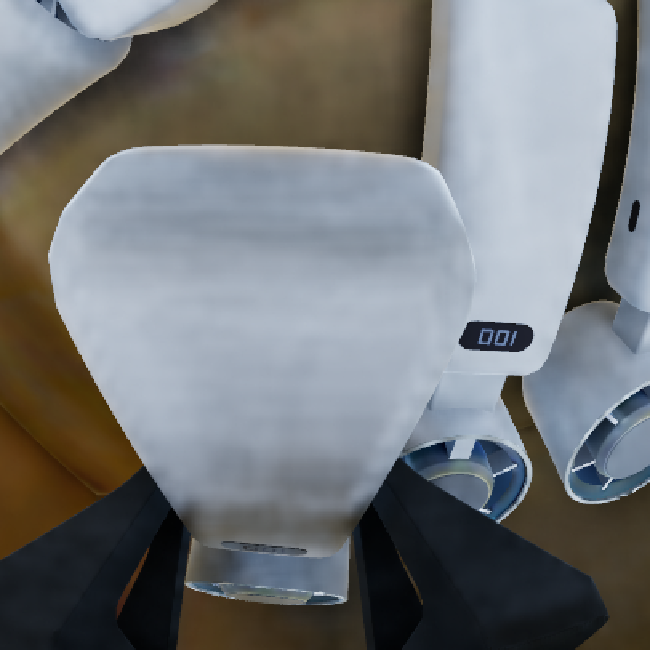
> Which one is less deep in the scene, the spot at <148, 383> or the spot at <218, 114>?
the spot at <148, 383>
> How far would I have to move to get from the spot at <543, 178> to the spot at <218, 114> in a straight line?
about 81mm
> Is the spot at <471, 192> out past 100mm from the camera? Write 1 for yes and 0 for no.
0
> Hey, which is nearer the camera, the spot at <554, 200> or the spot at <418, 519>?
the spot at <418, 519>
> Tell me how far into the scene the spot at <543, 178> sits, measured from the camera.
about 80mm
